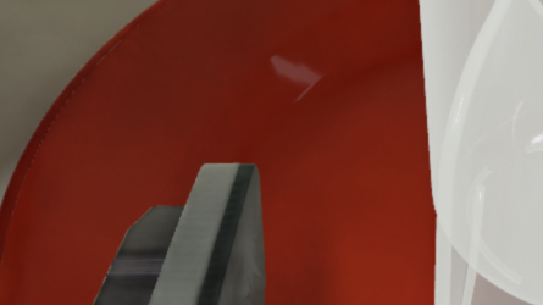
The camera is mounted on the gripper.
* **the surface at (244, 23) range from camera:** 231 mm
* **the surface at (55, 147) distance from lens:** 192 mm
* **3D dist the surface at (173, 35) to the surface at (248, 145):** 35 mm
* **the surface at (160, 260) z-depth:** 94 mm
